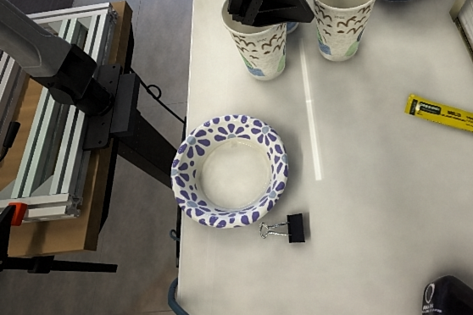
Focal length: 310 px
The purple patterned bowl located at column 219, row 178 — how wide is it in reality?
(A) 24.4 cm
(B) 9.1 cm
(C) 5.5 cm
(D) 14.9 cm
D
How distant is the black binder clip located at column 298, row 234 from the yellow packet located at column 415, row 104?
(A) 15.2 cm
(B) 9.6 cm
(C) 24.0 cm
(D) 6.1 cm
C
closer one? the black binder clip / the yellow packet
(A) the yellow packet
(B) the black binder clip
B
